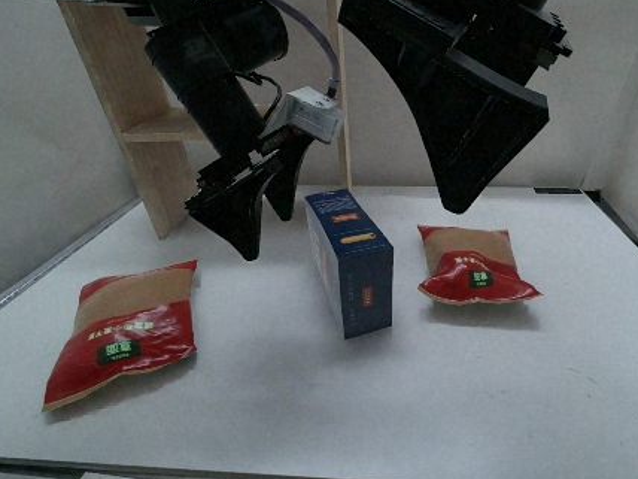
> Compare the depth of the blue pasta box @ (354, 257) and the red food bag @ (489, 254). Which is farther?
The red food bag is further away.
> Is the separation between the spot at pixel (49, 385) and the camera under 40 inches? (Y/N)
Y
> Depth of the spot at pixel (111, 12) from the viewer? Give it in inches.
Looks like 26.3 inches.
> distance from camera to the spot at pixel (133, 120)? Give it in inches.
I'd say 27.9 inches.
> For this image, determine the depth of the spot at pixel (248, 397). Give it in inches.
The camera is 17.4 inches from the spot at pixel (248, 397).
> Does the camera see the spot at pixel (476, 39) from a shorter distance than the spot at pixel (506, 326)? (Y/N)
Y
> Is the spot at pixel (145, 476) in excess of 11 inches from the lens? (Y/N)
Y
